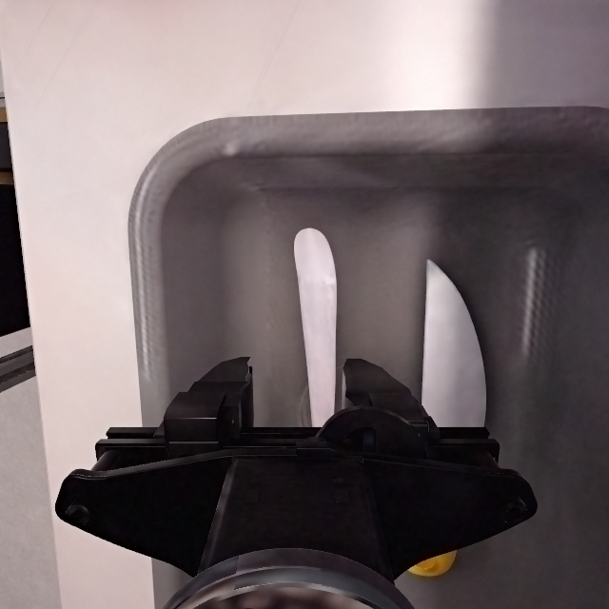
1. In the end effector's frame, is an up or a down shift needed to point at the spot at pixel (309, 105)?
up
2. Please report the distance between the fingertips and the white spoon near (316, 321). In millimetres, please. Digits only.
50
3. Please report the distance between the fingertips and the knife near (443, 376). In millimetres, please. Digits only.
70
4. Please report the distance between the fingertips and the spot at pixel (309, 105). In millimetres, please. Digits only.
93
